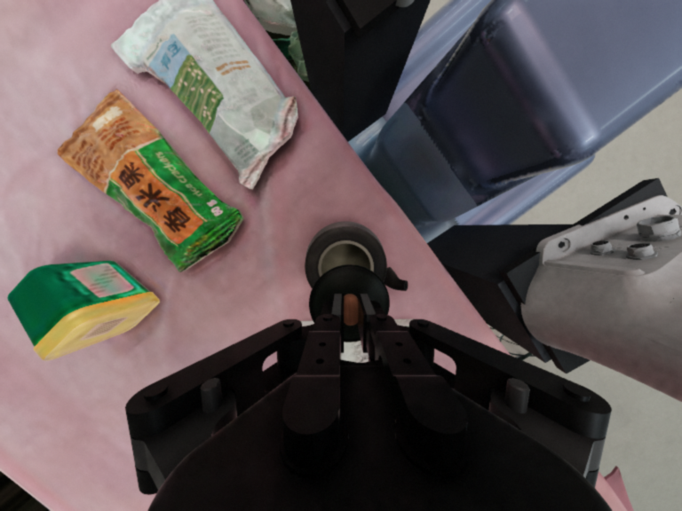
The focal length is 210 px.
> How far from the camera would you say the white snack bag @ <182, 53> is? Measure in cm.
about 21 cm
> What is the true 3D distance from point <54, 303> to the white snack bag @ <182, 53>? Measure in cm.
about 28 cm
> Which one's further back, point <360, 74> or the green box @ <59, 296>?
point <360, 74>
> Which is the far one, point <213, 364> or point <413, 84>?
point <413, 84>
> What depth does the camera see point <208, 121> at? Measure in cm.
about 23 cm
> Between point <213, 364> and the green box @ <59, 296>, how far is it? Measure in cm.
about 26 cm
